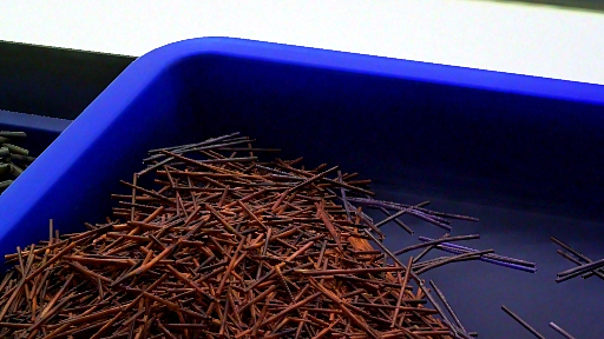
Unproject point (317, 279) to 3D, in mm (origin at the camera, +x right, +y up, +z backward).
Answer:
(4, -26, -561)

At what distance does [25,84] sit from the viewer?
0.70 m

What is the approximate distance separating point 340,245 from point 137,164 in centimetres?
8.2

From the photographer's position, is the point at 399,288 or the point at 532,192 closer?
the point at 399,288

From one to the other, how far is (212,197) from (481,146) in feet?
0.24

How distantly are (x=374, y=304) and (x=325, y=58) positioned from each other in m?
0.11

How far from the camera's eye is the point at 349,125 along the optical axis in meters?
0.64

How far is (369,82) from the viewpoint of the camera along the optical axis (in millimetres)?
637

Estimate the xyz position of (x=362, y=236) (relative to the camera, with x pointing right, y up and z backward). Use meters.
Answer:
(0.015, -0.017, -0.601)

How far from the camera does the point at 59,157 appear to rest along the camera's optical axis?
61.5cm

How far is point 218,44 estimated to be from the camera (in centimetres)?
65.9

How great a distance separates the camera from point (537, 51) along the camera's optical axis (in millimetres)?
1178

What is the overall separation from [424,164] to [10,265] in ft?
0.39

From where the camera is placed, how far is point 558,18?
4.012 ft

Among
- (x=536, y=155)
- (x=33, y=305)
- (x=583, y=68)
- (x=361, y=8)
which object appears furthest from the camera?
(x=361, y=8)

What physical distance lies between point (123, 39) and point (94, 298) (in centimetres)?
66.2

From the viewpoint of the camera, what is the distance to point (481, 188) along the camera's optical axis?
63.1cm

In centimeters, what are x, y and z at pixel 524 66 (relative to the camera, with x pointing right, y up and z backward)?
(10.9, 5.0, -115.8)

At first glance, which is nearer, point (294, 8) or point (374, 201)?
point (374, 201)

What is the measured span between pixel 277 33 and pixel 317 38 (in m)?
0.02

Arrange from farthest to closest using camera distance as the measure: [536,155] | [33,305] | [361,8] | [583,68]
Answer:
[361,8], [583,68], [536,155], [33,305]

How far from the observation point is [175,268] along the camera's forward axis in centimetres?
55.9

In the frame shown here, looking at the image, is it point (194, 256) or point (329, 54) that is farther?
point (329, 54)
